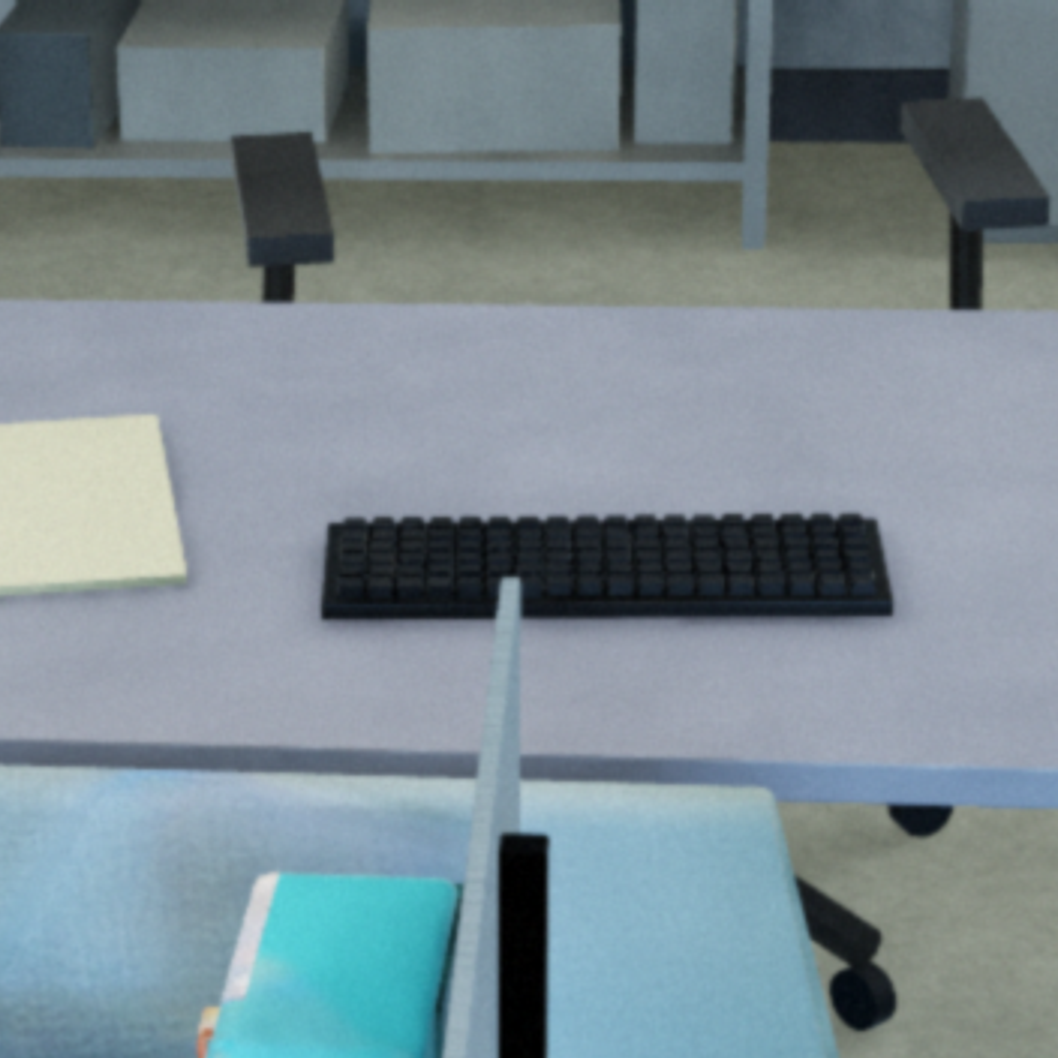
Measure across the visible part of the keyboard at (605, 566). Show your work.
Actual size ≈ 35.7 cm
Edges: (324, 566), (886, 566)
Size in the image = 886 - 324 = 562 px
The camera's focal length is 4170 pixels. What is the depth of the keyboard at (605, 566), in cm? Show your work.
Distance from the camera = focal length · actual size / size in the image = 4170 · 35.7 / 562 = 264.9 cm
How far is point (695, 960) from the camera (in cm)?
223.3
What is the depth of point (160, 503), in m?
2.821
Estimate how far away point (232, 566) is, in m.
2.742
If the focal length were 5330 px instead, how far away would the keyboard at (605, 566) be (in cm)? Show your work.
Distance from the camera = focal length · actual size / size in the image = 5330 · 35.7 / 562 = 338.6 cm
